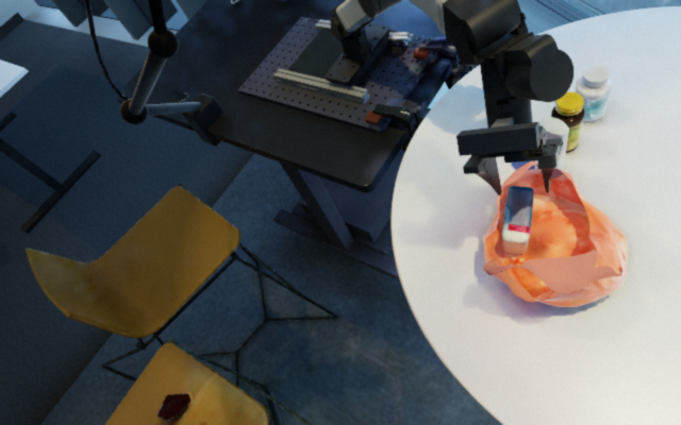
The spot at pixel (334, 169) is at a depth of 101.9 cm.
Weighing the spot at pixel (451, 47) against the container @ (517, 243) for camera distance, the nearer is the container @ (517, 243).
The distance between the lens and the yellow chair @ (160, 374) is 123.8 cm.
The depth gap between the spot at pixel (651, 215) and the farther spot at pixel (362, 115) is 34.1 cm.
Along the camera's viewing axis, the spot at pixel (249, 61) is 133.6 cm out.
